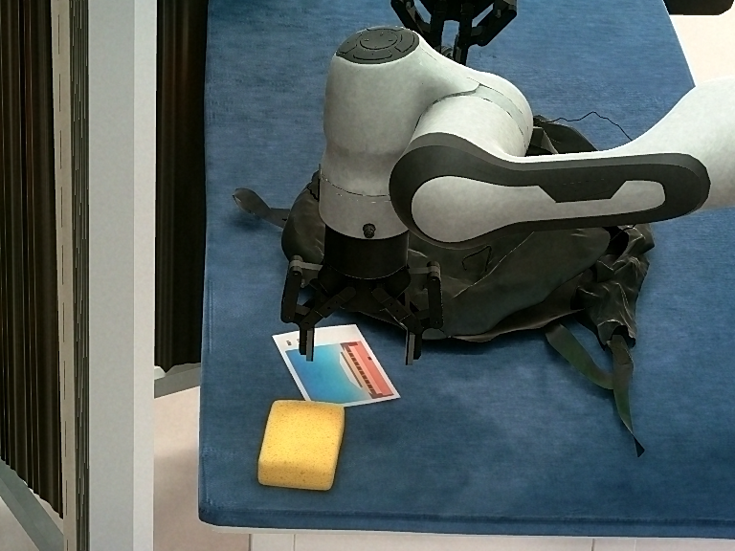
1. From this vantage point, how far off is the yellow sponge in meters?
2.3 meters
